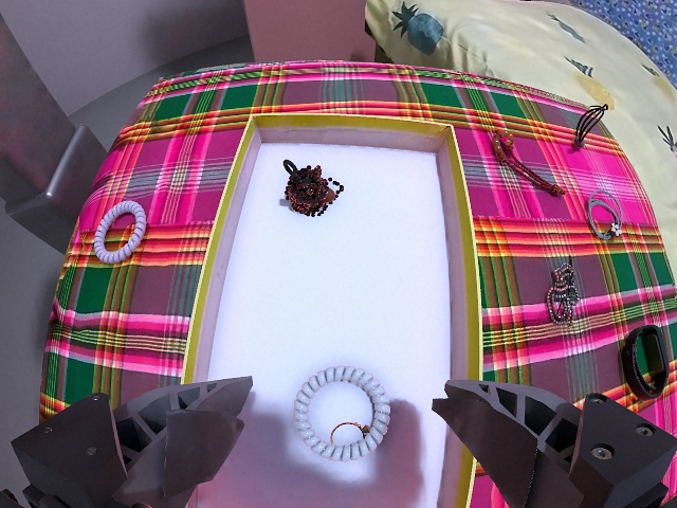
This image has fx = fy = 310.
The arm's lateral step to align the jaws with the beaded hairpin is 172 millimetres right.
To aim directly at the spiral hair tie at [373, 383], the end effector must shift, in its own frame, down.
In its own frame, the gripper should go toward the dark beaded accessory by 29 millimetres left and 99 millimetres up.
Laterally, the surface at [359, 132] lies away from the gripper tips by 12 millimetres right.
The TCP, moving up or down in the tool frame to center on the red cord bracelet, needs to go 161 millimetres up.
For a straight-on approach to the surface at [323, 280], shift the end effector 13 millimetres left and 38 millimetres up.
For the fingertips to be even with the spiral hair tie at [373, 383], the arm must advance 44 millimetres.
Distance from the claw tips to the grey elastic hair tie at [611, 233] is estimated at 278 millimetres.
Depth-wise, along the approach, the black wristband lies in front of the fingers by 34 millimetres.
